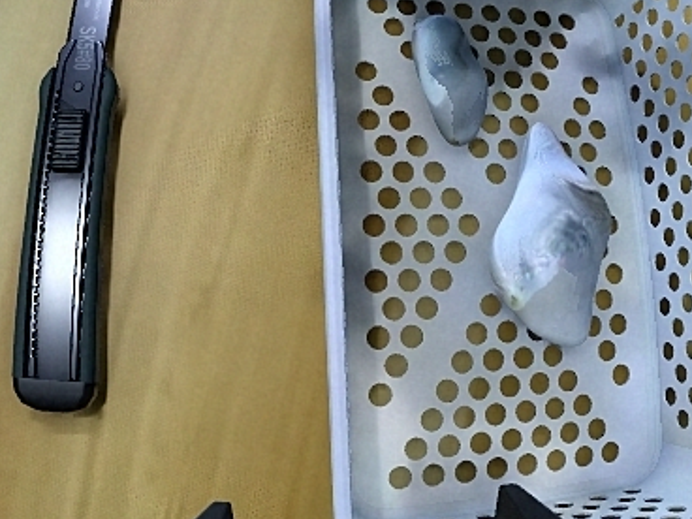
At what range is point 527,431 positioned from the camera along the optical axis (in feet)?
0.895

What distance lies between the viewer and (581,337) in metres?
0.269

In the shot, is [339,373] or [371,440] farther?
[371,440]

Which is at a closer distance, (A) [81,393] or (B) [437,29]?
(A) [81,393]

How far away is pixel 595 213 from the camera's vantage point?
26.1 cm

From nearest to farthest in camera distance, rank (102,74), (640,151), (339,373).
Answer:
(339,373) → (102,74) → (640,151)

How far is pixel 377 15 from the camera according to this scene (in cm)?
29.1

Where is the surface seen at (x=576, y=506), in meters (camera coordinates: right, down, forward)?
(0.096, 0.104, 0.255)

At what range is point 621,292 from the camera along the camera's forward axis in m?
0.290

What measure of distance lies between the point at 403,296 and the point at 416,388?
3.8 centimetres

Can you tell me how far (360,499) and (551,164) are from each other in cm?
15.9

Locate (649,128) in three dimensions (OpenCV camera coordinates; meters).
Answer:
(0.144, -0.060, 0.287)

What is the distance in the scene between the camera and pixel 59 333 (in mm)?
243

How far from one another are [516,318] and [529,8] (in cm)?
15.3

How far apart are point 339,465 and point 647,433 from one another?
18.0 centimetres

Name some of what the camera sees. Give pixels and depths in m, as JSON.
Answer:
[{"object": "black utility knife", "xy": [72, 179], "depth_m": 0.252}]

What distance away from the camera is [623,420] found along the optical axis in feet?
0.921

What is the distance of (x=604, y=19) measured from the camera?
0.311 metres
